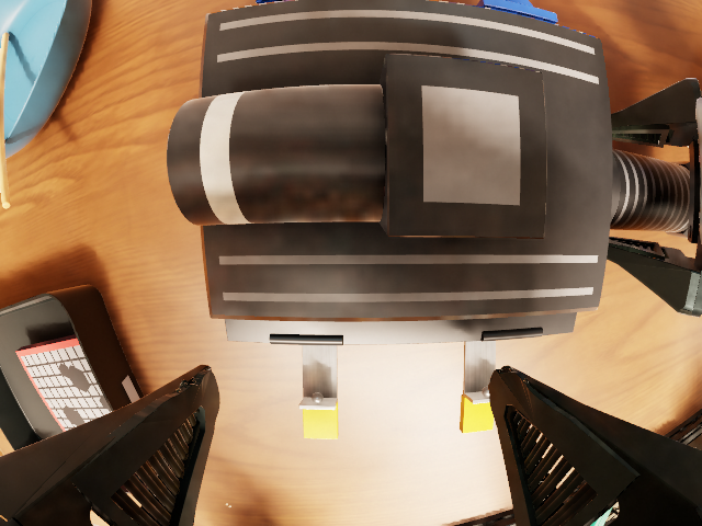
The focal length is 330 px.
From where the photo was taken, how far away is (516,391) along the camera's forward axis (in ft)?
0.258

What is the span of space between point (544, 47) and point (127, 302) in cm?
27.2

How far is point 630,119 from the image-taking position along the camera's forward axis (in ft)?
0.333

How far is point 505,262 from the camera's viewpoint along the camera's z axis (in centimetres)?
9.0

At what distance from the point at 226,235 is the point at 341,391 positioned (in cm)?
15.6

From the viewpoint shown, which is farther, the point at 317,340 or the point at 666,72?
the point at 666,72

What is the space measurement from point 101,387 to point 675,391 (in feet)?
1.719

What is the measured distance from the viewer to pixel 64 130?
0.567 ft

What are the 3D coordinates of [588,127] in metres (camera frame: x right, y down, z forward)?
(0.075, -0.043, 0.080)

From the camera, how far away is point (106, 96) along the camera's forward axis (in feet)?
0.553

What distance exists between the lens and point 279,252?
90mm

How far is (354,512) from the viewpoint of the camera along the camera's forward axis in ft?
0.795

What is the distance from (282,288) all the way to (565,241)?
0.087m

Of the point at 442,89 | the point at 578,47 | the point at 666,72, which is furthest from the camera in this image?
the point at 666,72

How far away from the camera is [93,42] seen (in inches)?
6.20

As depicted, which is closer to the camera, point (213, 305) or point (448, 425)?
point (213, 305)

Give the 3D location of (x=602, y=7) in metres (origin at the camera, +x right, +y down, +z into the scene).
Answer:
(0.191, -0.194, 0.144)
